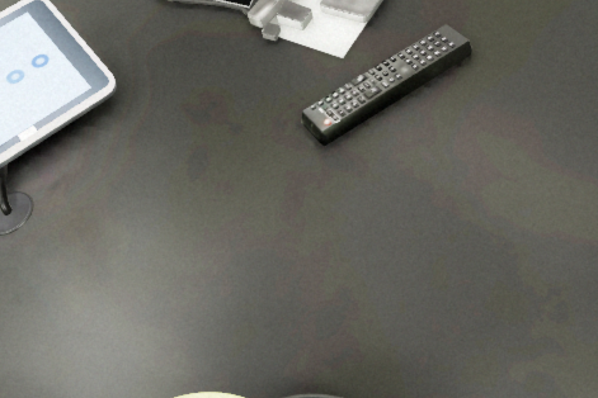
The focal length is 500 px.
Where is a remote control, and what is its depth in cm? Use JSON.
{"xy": [344, 117], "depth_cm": 52.4}
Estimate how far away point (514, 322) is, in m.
0.419
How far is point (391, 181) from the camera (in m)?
0.502
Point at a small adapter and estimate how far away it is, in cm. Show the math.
Position in the image: (290, 10)
Edges: (279, 10), (311, 21)
Span in the image = √((311 - 279)² + (21 - 10)²) = 34 px
Physical span ≈ 4.2 cm
Depth = focal length × physical span / span in the image = 500 × 4.2 / 34 = 61.8 cm
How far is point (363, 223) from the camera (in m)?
0.482
